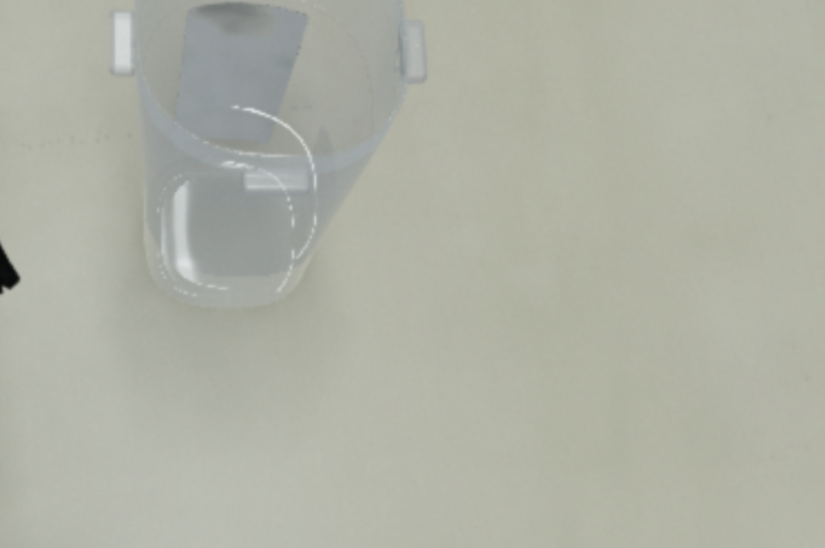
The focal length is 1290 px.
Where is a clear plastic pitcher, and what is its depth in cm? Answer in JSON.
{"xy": [248, 7], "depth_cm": 41.8}
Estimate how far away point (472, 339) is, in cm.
52.0
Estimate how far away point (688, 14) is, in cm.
58.7
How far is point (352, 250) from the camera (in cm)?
52.4
